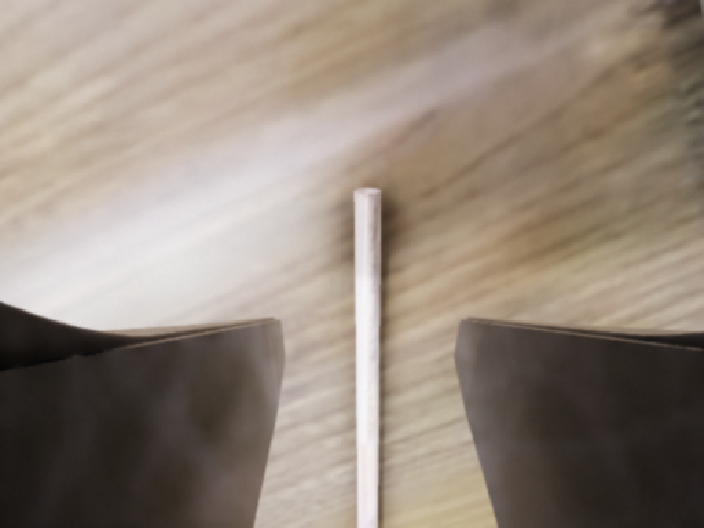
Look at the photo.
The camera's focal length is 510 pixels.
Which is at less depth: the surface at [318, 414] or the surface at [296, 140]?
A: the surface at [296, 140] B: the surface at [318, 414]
A
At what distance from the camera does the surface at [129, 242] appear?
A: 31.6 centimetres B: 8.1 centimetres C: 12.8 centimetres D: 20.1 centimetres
C
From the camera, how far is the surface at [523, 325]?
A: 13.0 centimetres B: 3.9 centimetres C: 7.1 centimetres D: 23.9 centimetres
C
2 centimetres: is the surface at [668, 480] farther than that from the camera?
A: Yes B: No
A
